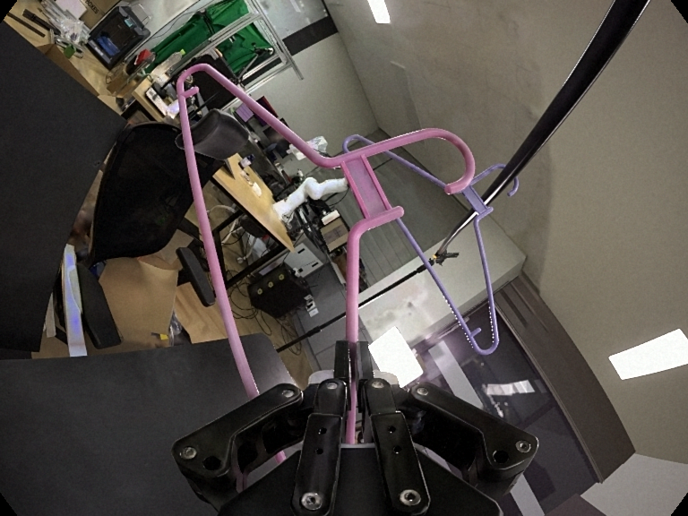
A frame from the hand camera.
### How far is the pink clothes hanger at (355, 161) from where the picture was taken? Report lengths in centimeters. Format: JSON
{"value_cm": 18.4}

### The clothes rack at (548, 124) further away than the purple clothes hanger at (474, 197)? Format: JSON
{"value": false}

### What's the camera depth reading for the spot at (90, 428)? Report lengths in centimeters. Format: JSON
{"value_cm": 26.7}

